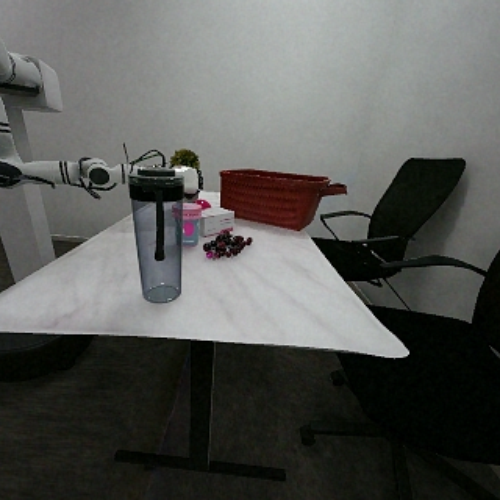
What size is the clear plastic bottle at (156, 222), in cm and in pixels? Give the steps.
True size ≈ 21.0 cm
Opposite edges: (156, 167), (156, 302)
Apparent size = 302 - 167 = 135 px
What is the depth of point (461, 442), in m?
0.496
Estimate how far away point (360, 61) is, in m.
1.764
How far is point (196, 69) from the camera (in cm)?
186.5
